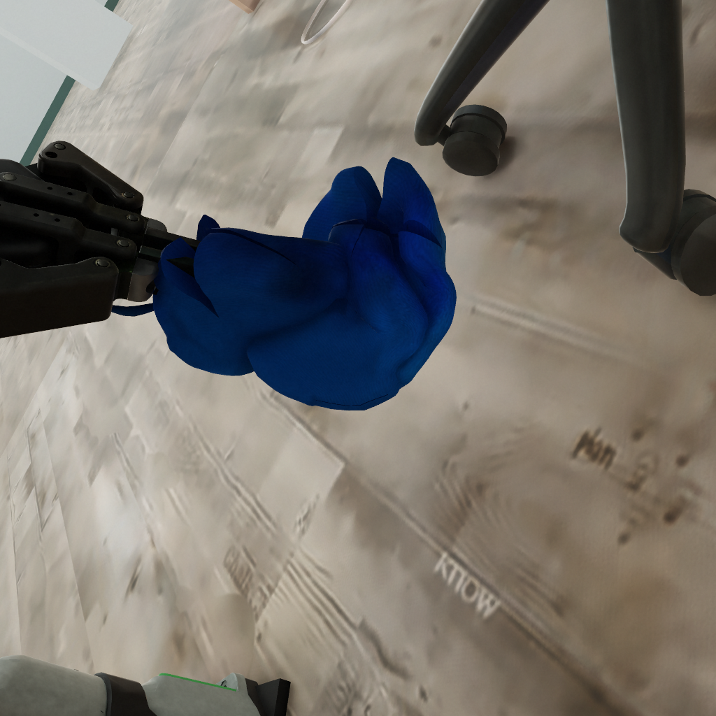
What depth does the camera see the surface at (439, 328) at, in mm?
398
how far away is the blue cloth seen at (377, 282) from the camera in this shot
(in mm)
402
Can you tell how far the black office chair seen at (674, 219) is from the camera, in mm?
551
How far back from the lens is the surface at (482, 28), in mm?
791
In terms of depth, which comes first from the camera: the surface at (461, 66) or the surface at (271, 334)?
surface at (271, 334)
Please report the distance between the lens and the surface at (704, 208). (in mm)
566
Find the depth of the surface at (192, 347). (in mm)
431
